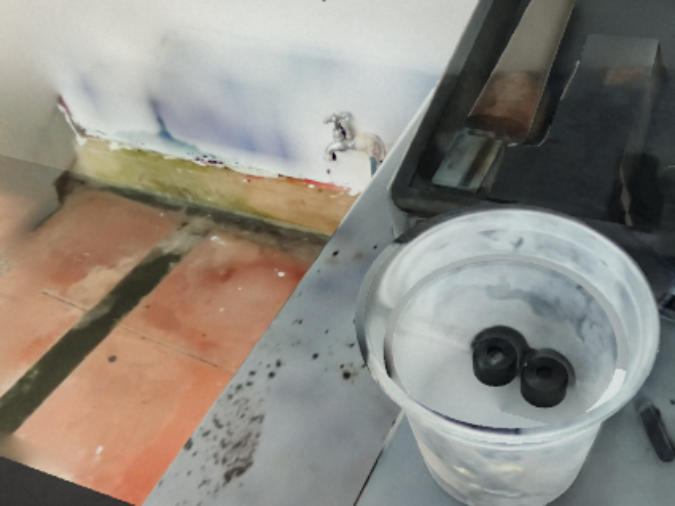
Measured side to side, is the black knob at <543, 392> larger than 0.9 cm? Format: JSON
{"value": true}

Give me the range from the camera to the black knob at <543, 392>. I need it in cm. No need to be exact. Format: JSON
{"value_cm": 33}

